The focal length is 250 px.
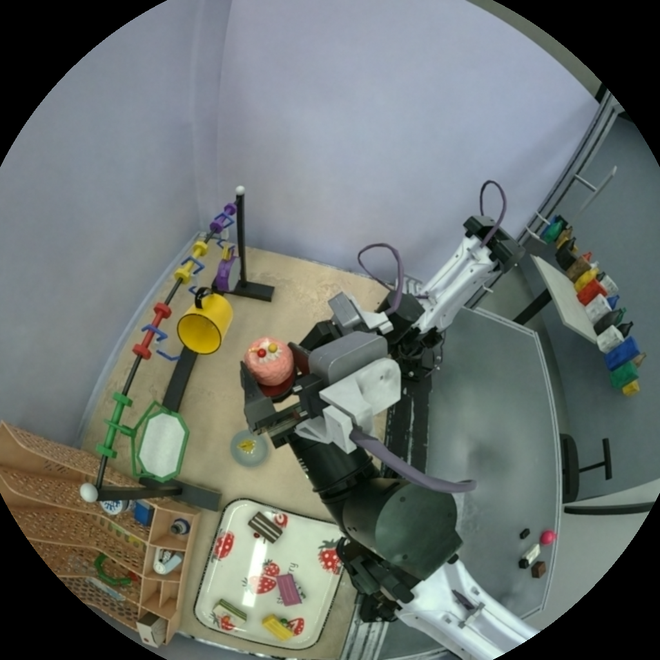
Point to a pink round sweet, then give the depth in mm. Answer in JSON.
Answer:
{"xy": [263, 356], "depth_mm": 245}

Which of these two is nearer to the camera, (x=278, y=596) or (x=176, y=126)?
(x=278, y=596)

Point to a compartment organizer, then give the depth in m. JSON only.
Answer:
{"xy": [162, 506], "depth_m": 0.305}

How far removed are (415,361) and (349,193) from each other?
1.620ft

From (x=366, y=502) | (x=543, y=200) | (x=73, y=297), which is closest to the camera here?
(x=366, y=502)

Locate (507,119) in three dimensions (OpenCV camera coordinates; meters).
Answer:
(0.428, -0.507, 0.350)

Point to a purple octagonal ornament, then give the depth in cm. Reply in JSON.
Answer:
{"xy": [229, 262], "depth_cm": 48.4}

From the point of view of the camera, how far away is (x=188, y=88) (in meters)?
0.383

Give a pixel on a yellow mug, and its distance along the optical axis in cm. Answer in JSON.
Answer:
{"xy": [198, 336], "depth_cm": 45.7}

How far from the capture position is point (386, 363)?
138mm

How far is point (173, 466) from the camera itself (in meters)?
0.291

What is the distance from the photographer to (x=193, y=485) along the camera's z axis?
0.395 m

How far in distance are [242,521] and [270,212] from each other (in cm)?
81.5

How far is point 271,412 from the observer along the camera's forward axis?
0.535ft

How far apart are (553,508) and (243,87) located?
1.567m

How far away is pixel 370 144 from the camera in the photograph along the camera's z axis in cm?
50.7

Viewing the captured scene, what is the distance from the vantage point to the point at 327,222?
2.352ft

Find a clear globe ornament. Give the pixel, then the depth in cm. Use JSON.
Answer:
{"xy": [251, 450], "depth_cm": 41.0}

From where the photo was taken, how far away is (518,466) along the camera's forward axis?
0.548 meters

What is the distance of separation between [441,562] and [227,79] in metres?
0.882

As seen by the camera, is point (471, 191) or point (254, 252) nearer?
point (471, 191)

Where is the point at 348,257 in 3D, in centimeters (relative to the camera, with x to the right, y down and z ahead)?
(6.1, -24.0, 81.4)
